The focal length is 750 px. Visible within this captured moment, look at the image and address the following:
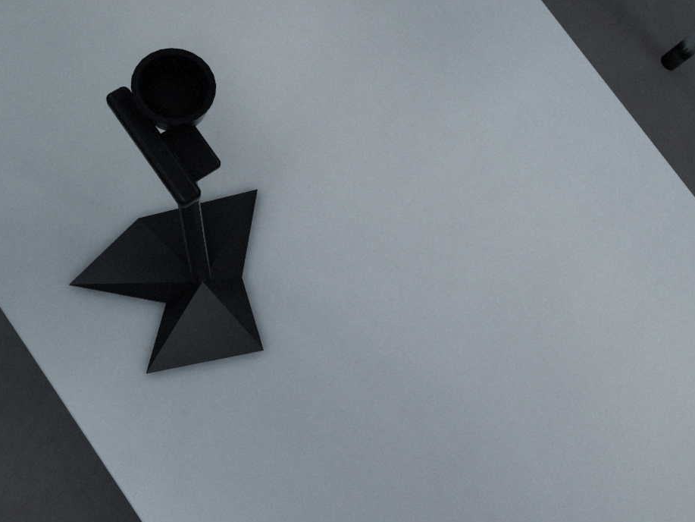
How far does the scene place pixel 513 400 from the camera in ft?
2.084

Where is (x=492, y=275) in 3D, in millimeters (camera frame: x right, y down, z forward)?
(127, 12, 658)

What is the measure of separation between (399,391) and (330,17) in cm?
34.4

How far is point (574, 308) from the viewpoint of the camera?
665mm

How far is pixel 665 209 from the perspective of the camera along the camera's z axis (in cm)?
70.6

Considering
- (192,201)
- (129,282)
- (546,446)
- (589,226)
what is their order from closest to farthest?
1. (192,201)
2. (129,282)
3. (546,446)
4. (589,226)

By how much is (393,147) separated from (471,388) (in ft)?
0.723

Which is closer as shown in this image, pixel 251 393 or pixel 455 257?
pixel 251 393

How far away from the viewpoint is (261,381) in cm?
60.0

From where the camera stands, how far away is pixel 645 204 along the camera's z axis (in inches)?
27.68

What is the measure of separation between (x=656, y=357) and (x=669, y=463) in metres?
0.091

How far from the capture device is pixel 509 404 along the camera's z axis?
2.079 ft

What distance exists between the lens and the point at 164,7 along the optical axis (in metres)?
0.658

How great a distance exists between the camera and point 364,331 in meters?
0.625

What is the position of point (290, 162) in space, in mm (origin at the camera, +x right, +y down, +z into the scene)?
(-49, -85, 647)

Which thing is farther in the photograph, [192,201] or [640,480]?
[640,480]

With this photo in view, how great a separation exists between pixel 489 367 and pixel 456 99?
0.807 feet
